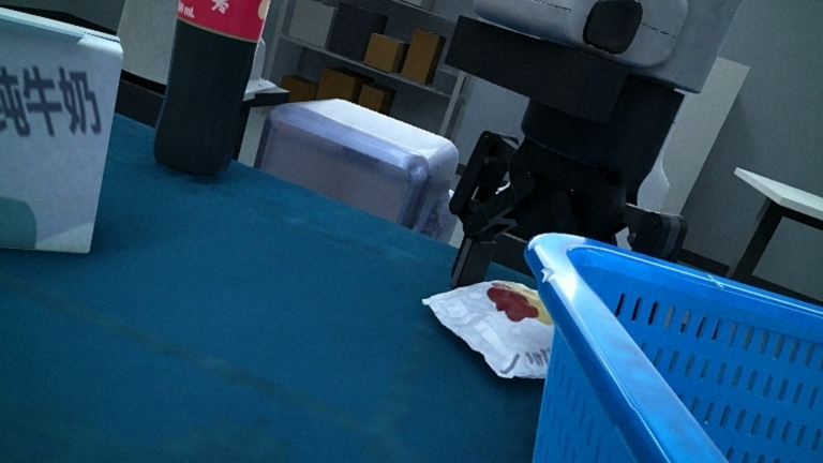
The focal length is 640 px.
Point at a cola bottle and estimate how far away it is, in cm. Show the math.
Location: (208, 146)
Opposite edges: (168, 76), (245, 91)
Span in pixels = sqrt((245 - 168)**2 + (91 - 76)**2) = 78 px
Physical span ~ 5.5 cm
Distance = focal length * physical span / span in pixels = 640 * 5.5 / 78 = 45.1 cm
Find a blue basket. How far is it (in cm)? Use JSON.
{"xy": [593, 376], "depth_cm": 15.1}
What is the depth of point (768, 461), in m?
0.274
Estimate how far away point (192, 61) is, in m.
0.454
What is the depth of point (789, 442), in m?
0.274
